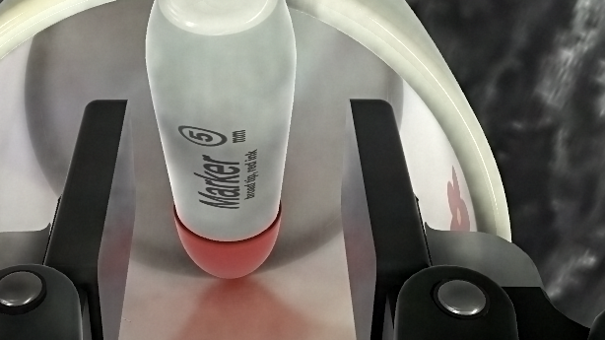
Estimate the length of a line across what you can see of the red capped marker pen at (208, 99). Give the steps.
Real size ≈ 2.0 cm
Edges: (151, 99), (293, 99)
Size in the image = 293 − 151 = 142 px
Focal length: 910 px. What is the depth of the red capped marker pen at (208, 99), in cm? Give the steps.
Distance from the camera = focal length × real size / size in the image = 910 × 2.0 / 142 = 12.8 cm
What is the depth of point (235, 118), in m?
0.12
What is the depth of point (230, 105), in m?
0.12
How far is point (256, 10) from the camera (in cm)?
10.4
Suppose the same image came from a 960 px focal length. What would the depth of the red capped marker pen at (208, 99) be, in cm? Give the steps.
Distance from the camera = focal length × real size / size in the image = 960 × 2.0 / 142 = 13.5 cm
